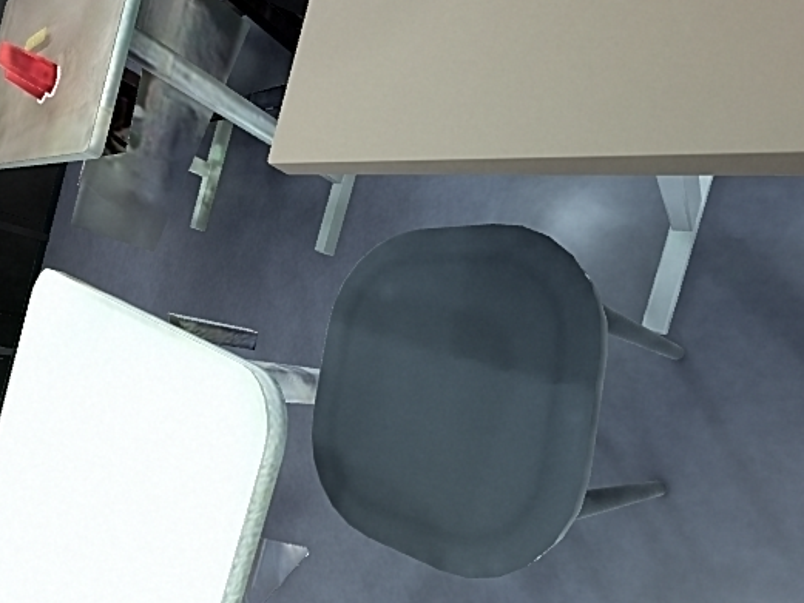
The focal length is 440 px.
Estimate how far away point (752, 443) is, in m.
0.846
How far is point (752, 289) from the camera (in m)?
0.878
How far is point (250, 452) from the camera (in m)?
0.314
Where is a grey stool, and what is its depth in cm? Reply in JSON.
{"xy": [460, 488], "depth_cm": 39.5}
